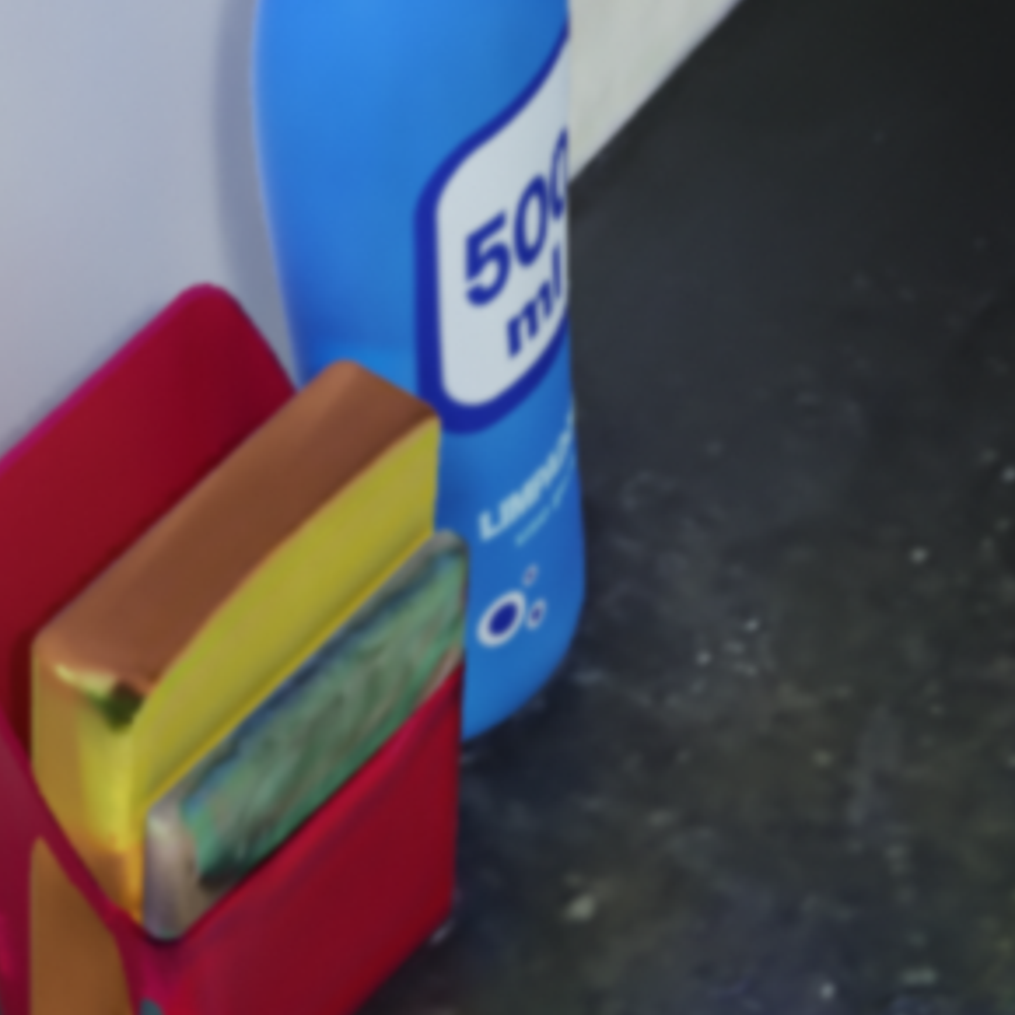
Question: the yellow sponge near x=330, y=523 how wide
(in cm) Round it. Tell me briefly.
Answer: Roughly 8 cm.

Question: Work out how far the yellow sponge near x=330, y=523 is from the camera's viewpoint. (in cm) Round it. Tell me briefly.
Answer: 106 cm, roughly.

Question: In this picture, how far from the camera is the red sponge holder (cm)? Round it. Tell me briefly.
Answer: Close to 109 cm.

